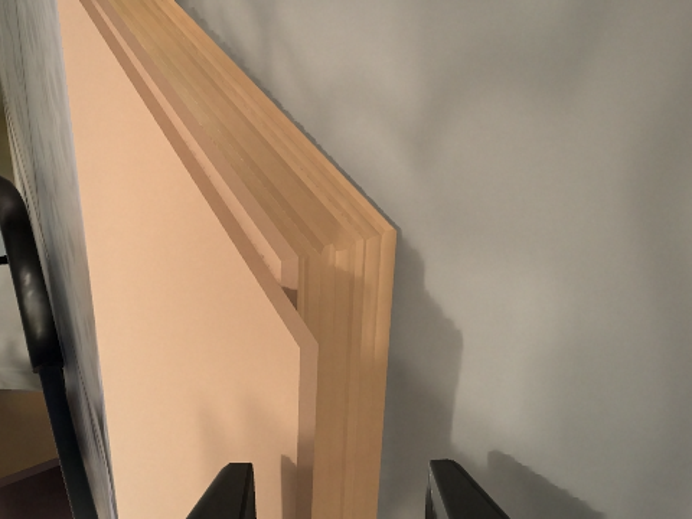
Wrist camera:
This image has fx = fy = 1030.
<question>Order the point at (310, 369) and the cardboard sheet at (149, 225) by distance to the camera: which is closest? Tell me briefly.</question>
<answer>Looks like the point at (310, 369).</answer>
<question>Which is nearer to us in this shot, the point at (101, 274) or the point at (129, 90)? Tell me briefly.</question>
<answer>The point at (129, 90) sits closer.</answer>
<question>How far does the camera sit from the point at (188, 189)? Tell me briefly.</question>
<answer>Approximately 5.3 inches.</answer>
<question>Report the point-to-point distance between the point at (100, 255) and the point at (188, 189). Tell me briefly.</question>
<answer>That's roughly 3.8 inches.</answer>
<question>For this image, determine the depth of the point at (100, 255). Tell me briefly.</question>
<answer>The point at (100, 255) sits about 8.8 inches away.</answer>
